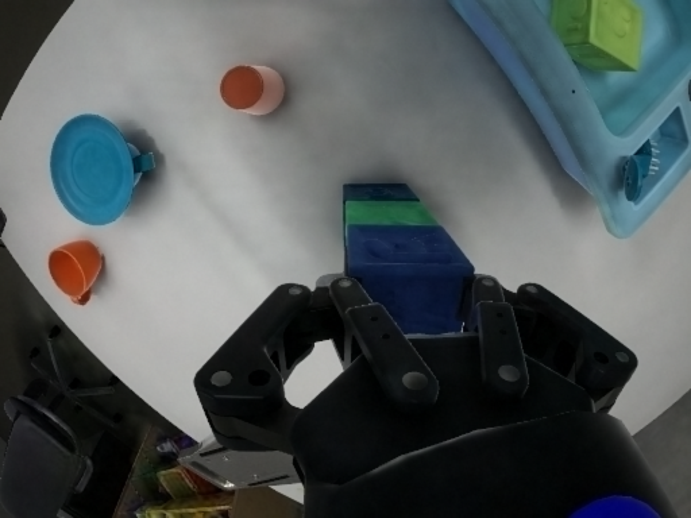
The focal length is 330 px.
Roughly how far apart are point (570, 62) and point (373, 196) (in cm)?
16.7

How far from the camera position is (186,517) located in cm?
96.7

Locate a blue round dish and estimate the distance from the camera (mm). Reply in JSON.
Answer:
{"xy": [84, 161], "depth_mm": 214}

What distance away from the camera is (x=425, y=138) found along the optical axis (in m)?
0.26

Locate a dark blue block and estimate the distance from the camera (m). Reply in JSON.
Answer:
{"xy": [386, 194], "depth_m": 0.242}

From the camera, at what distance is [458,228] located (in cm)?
29.6

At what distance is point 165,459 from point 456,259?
6.195ft

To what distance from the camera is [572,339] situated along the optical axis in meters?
0.10

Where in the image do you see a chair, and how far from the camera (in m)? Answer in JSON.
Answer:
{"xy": [35, 455], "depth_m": 0.790}

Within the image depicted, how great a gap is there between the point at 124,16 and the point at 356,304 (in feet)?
1.07

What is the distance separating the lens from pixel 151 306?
13.05 inches

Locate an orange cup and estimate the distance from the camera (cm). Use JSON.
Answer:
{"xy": [251, 99], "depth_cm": 19.7}

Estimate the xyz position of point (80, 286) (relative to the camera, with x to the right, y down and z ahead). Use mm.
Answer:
(-297, 31, 290)

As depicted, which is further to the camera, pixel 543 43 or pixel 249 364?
pixel 543 43

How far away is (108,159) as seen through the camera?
0.22 meters

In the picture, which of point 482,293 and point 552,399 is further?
point 482,293

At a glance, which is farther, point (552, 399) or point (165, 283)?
point (165, 283)

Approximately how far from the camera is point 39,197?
269 mm

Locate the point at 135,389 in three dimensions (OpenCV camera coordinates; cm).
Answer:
(-30.9, 19.1, 39.7)

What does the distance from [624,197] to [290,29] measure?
0.29 meters

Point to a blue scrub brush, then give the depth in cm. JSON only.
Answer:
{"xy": [637, 163], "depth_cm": 14.7}

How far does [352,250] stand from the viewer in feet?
0.48
